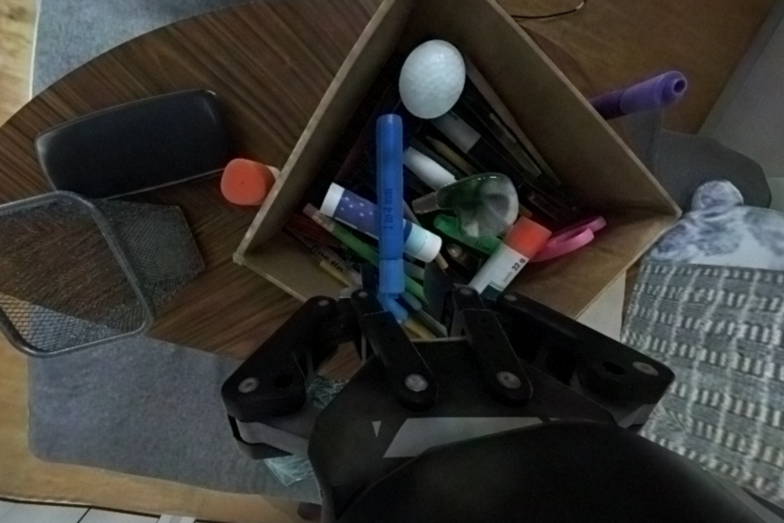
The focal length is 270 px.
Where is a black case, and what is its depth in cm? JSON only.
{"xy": [138, 155], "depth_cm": 21.4}
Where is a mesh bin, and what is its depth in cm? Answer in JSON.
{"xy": [124, 231], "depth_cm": 26.4}
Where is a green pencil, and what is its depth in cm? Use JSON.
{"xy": [334, 228], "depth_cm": 20.4}
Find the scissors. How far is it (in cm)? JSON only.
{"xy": [555, 240], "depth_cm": 22.4}
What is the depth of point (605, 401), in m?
0.082
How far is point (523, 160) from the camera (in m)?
0.214
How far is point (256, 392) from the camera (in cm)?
7.5
